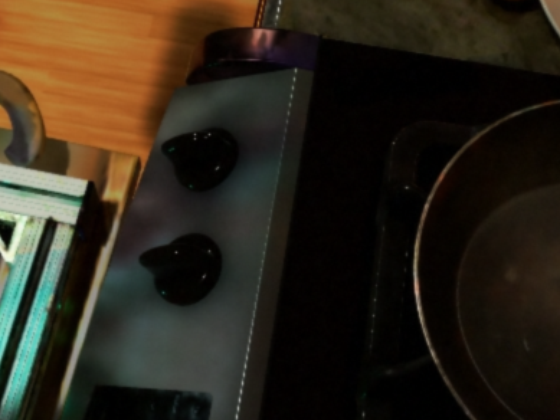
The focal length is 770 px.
Of the spot at (255, 88) and the spot at (313, 377), the lower depth value goes to the spot at (313, 377).
A straight line from the stove knob at (199, 258) to the spot at (255, 88) would be 13.2 cm long.
Of the spot at (233, 406) and the spot at (487, 69), the camera is closer to the spot at (233, 406).
In the real scene, the spot at (0, 170) and the spot at (277, 379) are separated by 29.2 cm, point to point.
The spot at (117, 161) and the spot at (233, 406) are 28.6 cm apart.
